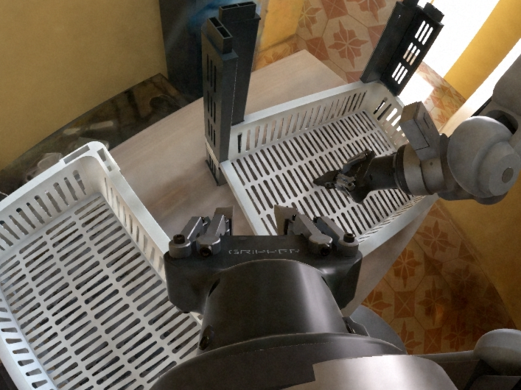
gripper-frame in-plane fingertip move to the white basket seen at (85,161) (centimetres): left by 22.8, up by 2.6
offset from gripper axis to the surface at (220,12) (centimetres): left by 3.2, up by 18.6
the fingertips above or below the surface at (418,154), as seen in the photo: below
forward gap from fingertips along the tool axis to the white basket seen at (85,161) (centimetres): 11.3
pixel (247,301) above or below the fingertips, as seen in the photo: below
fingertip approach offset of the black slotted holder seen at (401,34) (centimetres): 22.7
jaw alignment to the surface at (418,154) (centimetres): right by 20.2, up by 4.2
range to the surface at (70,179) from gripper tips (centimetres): 27.5
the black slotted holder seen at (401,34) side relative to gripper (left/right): right
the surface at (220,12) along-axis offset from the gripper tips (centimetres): 4.1
